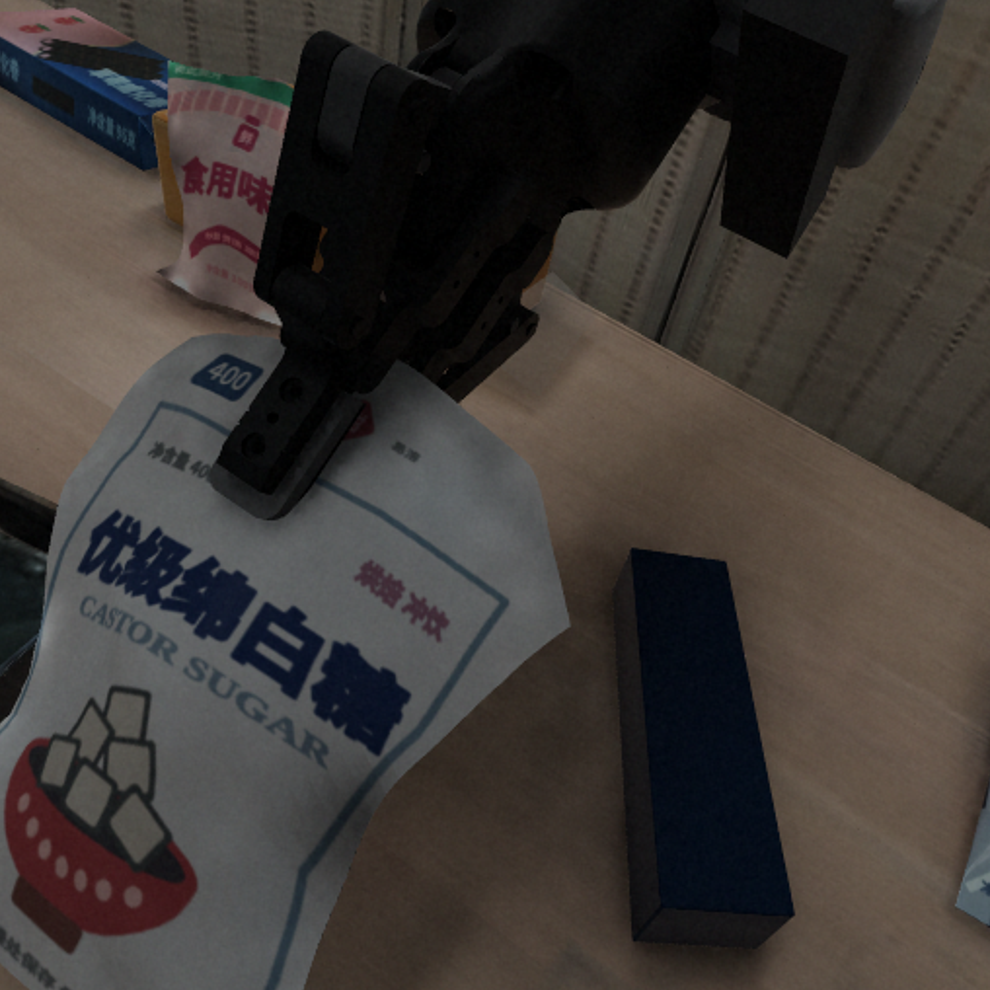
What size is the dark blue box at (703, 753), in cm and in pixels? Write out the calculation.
Real span ~ 16.4 cm
Edges: (692, 557), (714, 946)
Span in pixels = sqrt((714 - 692)**2 + (946 - 557)**2) = 390 px
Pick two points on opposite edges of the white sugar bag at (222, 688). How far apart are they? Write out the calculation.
Real span ~ 17.0 cm
Edges: (13, 974), (442, 391)
Span in pixels = sqrt((442 - 13)**2 + (974 - 391)**2) = 724 px
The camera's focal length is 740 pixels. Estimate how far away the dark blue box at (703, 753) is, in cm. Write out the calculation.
Depth = focal length * real span / span in pixels = 740 * 16.4 / 390 = 31.1 cm
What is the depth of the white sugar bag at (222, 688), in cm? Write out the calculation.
Depth = focal length * real span / span in pixels = 740 * 17.0 / 724 = 17.4 cm
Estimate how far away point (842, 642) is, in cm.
40.8
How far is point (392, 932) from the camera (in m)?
0.259
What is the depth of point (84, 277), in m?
0.470
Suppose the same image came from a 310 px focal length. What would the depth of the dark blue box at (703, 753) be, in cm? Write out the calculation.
Depth = focal length * real span / span in pixels = 310 * 16.4 / 390 = 13.0 cm
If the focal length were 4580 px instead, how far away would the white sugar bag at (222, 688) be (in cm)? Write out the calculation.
Depth = focal length * real span / span in pixels = 4580 * 17.0 / 724 = 107.5 cm
